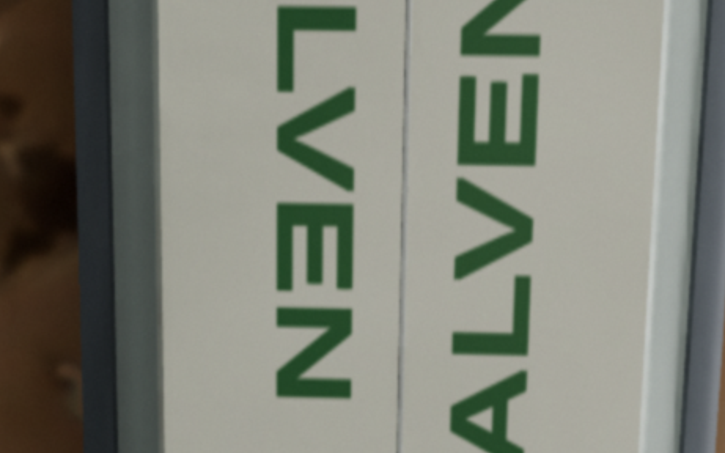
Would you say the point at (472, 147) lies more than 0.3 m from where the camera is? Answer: No
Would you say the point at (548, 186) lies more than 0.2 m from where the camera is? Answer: No
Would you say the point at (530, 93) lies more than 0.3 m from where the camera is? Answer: No
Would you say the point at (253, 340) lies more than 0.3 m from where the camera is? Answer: No
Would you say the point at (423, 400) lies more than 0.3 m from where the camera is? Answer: No
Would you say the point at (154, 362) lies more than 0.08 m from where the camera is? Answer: Yes
